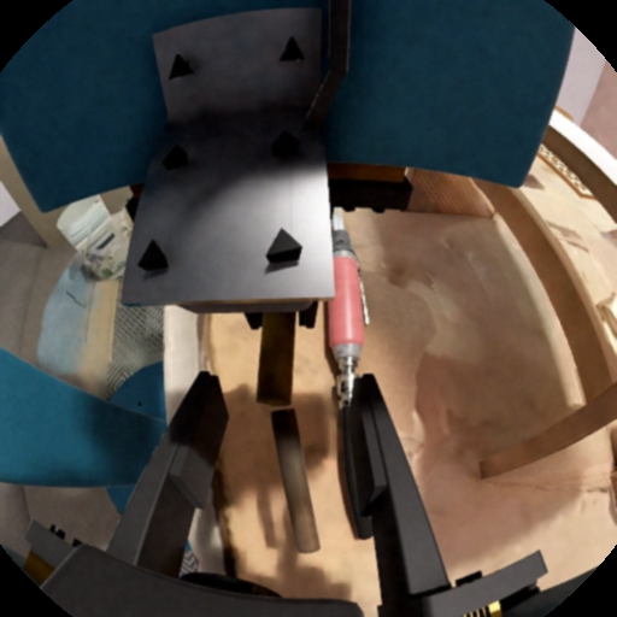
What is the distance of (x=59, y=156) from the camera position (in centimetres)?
3.5

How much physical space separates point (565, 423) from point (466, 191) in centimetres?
28.6

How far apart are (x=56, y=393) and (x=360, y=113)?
38.8 centimetres

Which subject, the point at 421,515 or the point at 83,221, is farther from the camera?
the point at 83,221

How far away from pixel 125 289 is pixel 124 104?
3.8 cm

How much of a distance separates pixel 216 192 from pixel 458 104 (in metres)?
0.05

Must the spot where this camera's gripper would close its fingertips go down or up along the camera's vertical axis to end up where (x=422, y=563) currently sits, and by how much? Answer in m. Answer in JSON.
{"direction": "down", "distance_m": 0.016}

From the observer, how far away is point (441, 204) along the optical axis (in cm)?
29.2

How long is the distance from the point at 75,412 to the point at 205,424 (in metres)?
0.34

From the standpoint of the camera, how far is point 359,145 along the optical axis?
0.146ft

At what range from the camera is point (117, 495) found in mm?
491

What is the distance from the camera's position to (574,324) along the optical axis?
13.5 cm

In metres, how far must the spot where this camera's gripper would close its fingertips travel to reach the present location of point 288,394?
0.003

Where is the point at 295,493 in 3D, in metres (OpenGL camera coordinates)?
(-0.004, -0.064, -0.078)

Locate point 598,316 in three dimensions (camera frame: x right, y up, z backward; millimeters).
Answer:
(224, -6, -119)

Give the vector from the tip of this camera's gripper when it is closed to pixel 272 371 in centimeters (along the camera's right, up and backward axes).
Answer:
(-0.5, 0.9, -0.5)

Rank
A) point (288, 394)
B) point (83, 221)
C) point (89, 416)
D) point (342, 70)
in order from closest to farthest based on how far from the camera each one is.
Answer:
point (342, 70), point (288, 394), point (89, 416), point (83, 221)

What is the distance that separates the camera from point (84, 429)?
9.62 inches

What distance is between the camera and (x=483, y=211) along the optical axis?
0.30 m

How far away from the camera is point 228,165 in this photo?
3.2cm

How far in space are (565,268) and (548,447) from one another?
13.9 cm

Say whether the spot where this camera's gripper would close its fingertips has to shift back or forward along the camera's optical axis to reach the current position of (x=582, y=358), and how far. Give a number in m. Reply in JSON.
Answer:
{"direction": "forward", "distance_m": 0.033}

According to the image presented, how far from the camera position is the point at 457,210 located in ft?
0.98

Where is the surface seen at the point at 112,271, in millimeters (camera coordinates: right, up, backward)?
(-1057, 198, -1168)

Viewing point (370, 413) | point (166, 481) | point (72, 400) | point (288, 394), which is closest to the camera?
point (166, 481)

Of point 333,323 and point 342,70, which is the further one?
point 333,323

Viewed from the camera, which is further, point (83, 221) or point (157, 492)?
point (83, 221)
